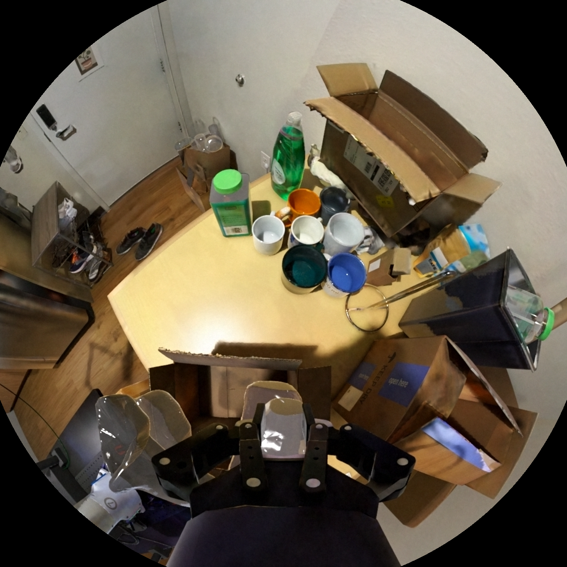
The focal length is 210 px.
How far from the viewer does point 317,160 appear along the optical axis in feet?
1.75

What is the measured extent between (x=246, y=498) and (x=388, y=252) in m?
0.54

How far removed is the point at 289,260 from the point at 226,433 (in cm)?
44.7

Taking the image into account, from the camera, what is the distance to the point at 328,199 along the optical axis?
0.58m

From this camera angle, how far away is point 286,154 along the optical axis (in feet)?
1.41

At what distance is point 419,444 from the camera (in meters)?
0.19

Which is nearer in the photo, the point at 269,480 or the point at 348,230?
the point at 269,480

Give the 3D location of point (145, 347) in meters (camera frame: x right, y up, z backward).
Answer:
(-0.371, -0.173, -0.464)

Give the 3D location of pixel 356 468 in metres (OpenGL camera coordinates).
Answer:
(0.045, -0.115, -0.090)

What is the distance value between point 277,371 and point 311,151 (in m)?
0.62

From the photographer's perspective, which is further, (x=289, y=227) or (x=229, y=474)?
(x=289, y=227)

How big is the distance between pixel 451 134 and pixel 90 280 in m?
2.06

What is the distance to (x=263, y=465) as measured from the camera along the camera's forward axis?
0.07 m

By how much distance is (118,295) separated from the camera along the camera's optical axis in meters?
0.49

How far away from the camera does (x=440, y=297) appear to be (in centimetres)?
40.1

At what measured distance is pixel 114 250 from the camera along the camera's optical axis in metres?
1.30

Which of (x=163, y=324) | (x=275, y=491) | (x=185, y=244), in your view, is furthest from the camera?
(x=185, y=244)
